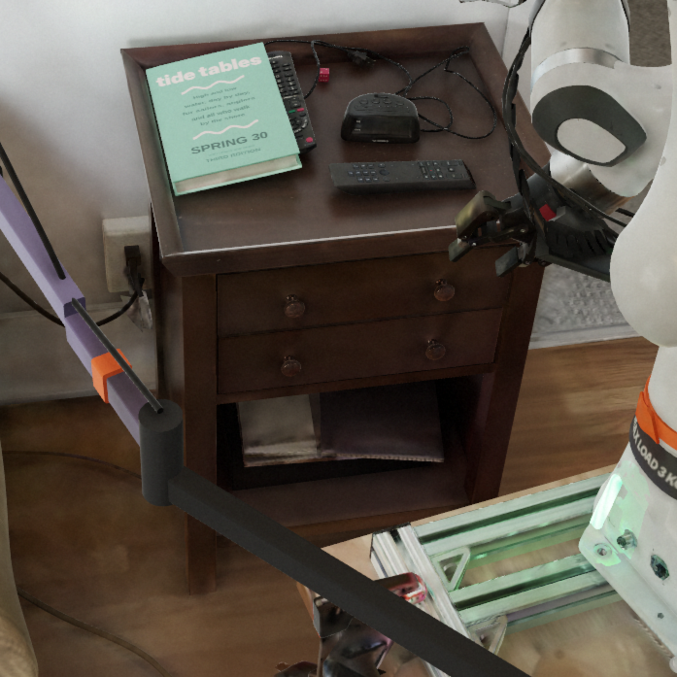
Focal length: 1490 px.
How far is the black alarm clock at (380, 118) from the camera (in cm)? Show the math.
Real size: about 9.5 cm
Opposite edges: (342, 118), (418, 118)
Size in pixels = 418 - 342 = 76 px
Distance from the camera = focal length * real size / size in pixels = 1490 * 9.5 / 76 = 186.2 cm
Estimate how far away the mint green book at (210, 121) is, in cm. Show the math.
Real size: about 15.8 cm
Opposite edges: (160, 133), (283, 104)
Size in pixels = sqrt((283 - 160)^2 + (133 - 104)^2) = 126 px
Distance from the camera = focal length * real size / size in pixels = 1490 * 15.8 / 126 = 186.8 cm
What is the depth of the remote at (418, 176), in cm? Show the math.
Real size: about 17.6 cm
Opposite edges: (332, 180), (471, 174)
Size in pixels = sqrt((471 - 332)^2 + (180 - 174)^2) = 139 px
Distance from the camera = focal length * real size / size in pixels = 1490 * 17.6 / 139 = 188.7 cm
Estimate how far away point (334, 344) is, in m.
1.884
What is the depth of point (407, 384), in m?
2.243
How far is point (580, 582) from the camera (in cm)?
131.5
